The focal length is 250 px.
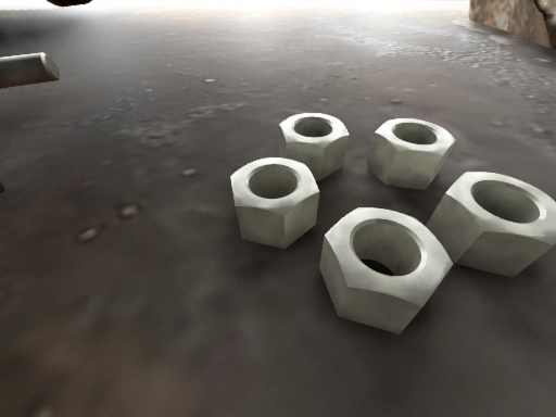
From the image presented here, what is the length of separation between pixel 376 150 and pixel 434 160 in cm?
1.6

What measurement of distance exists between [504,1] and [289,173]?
0.26m

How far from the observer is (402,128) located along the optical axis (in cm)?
7.9

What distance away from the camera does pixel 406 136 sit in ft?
0.27

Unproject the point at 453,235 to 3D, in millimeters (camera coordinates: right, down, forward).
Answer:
(39, 6, 56)

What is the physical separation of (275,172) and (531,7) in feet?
0.72

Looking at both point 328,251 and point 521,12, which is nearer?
point 328,251

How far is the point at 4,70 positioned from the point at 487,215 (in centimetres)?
19.2

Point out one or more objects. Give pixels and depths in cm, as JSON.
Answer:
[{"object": "lug nut", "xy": [281, 188], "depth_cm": 6.9}]

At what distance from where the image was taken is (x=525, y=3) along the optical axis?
0.546 feet

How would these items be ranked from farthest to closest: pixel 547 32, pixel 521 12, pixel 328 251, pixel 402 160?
pixel 521 12
pixel 547 32
pixel 402 160
pixel 328 251

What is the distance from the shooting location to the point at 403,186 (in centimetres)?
7.6

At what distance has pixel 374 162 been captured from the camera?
3.16 inches

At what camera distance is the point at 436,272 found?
42 millimetres

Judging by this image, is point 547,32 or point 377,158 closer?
point 377,158

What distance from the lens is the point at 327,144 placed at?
72mm

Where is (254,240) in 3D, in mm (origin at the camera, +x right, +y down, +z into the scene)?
(-6, 8, 63)

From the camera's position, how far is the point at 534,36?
0.544ft
